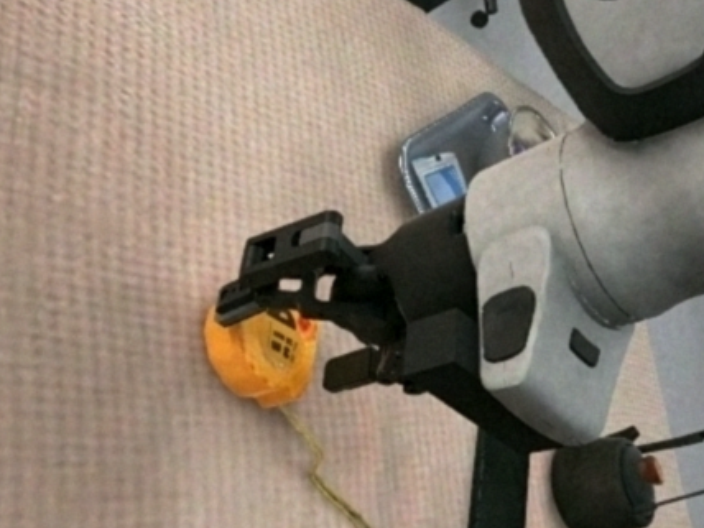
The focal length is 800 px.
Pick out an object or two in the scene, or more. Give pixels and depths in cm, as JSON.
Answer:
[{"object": "yellow tape measure", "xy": [252, 362], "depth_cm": 45.6}, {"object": "black smartphone", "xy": [490, 487], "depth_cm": 65.3}, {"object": "black teapot", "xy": [589, 484], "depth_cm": 72.4}]

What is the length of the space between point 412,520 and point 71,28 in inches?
15.70

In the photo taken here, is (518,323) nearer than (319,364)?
Yes

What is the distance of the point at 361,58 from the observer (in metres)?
0.72

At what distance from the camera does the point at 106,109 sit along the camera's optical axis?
470 millimetres

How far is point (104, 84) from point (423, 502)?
366mm

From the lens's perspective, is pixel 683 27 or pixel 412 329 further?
pixel 412 329

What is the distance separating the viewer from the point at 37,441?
36.9cm

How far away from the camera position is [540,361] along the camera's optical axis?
31.8 centimetres

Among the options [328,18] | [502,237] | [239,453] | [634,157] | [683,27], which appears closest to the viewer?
[683,27]

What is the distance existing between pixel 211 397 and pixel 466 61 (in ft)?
1.81

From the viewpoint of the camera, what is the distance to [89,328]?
413 mm

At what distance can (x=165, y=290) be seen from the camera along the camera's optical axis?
1.515 ft

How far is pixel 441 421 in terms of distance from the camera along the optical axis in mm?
643

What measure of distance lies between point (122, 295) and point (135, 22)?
0.617 feet

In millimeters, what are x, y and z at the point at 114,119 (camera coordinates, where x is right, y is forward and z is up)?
(-141, 472, 86)

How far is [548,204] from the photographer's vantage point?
334 millimetres

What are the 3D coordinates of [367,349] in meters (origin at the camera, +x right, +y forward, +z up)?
(0.009, 0.492, -0.053)
